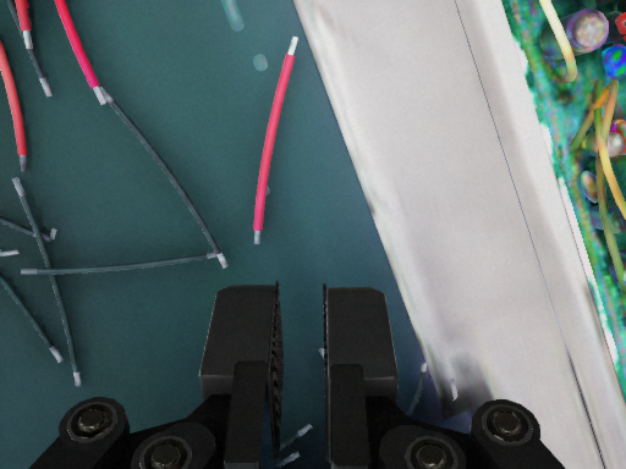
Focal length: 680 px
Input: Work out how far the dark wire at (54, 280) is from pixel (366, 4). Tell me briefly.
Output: approx 10.3 cm
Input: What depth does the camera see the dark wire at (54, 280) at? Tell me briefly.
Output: Somewhere near 16.4 cm.
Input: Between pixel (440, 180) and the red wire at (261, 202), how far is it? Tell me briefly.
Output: The distance is about 4.8 cm.
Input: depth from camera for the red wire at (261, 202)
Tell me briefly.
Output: 16.5 cm.
